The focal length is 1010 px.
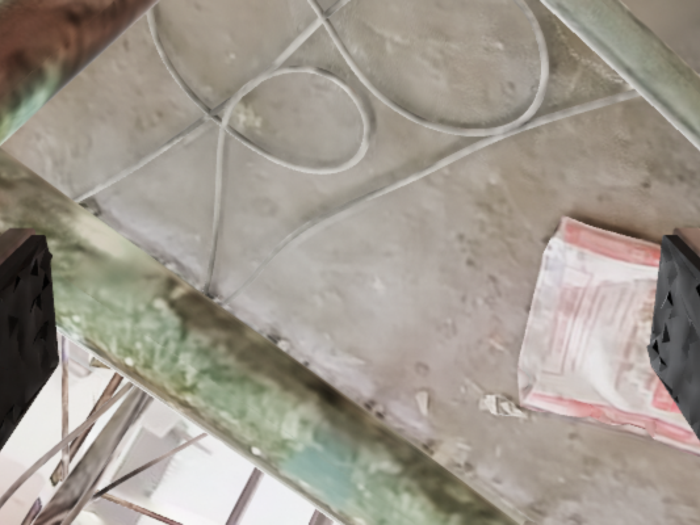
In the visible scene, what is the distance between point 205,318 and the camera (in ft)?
1.17

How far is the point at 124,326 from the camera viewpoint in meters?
0.35

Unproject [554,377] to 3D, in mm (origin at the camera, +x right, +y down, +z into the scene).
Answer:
(394, 221, 1931)

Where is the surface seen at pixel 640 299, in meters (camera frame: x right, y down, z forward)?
(0.507, 0.065, 1.753)

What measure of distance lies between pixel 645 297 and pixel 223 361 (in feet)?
4.93

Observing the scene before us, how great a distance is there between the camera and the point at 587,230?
5.555 ft

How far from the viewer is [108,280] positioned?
34.5 centimetres

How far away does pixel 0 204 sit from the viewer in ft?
1.11

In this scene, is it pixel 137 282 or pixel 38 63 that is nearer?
pixel 137 282

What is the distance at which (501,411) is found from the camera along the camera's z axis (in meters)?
2.08

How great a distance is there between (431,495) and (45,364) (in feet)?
0.79

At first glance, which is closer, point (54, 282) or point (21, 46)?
point (54, 282)

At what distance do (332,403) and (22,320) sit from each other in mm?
231

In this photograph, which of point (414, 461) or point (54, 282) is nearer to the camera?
point (54, 282)

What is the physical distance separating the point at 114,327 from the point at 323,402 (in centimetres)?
7.9

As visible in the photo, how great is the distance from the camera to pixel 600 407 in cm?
194.8

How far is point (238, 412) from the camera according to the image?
1.166ft
